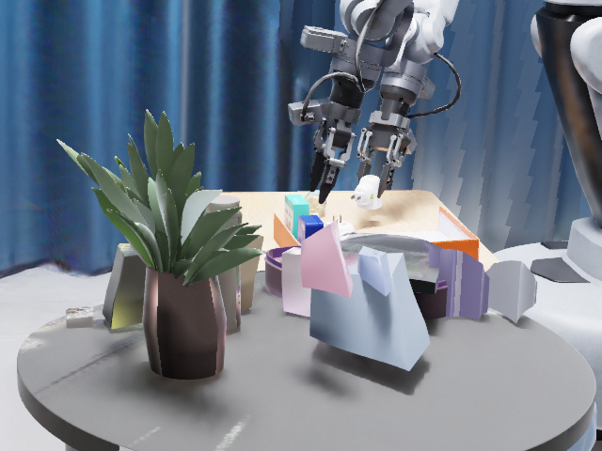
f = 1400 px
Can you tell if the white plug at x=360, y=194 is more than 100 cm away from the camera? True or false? True.
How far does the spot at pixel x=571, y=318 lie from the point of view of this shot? Around 241 cm.
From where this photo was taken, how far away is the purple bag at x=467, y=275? Around 189 cm.
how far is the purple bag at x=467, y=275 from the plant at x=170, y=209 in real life Around 49 cm.
